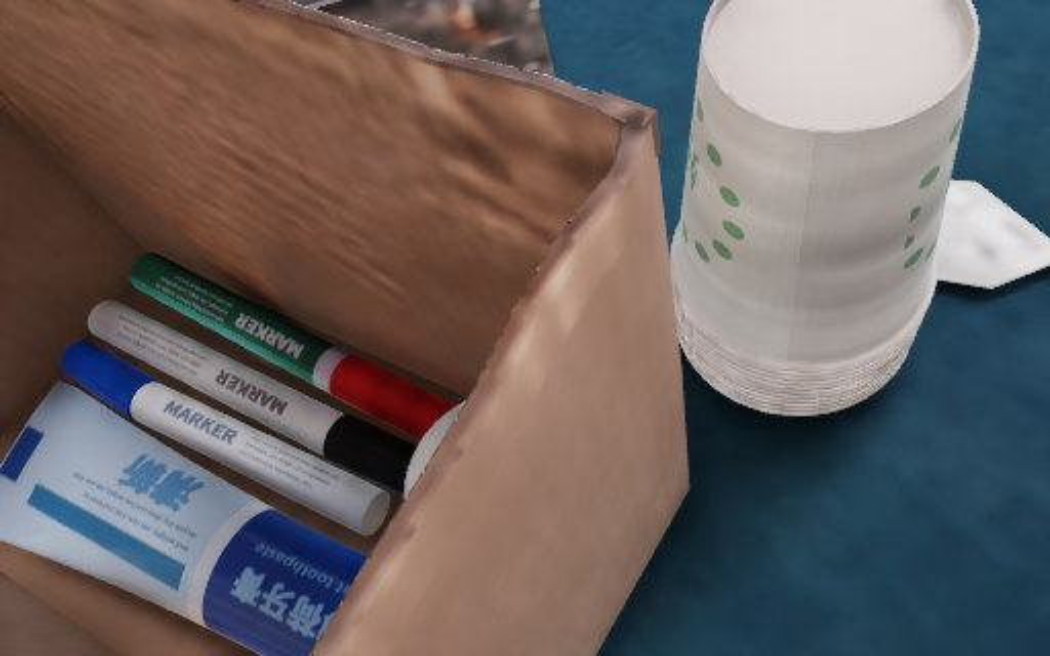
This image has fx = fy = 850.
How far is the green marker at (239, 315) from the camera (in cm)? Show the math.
Actual size ≈ 1.5 cm
Edges: (228, 337), (248, 299)
Size in pixels = √((248 - 228)² + (337 - 299)²) = 43 px
Distance from the camera = focal length × actual size / size in pixels = 850 × 1.5 / 43 = 29.7 cm
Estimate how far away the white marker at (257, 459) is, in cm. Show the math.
Actual size ≈ 1.4 cm
Edges: (249, 477), (270, 435)
Size in pixels = √((270 - 249)² + (477 - 435)²) = 47 px
Distance from the camera = focal length × actual size / size in pixels = 850 × 1.4 / 47 = 25.3 cm
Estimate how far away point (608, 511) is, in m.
0.176
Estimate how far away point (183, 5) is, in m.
0.153
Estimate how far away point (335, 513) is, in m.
0.254
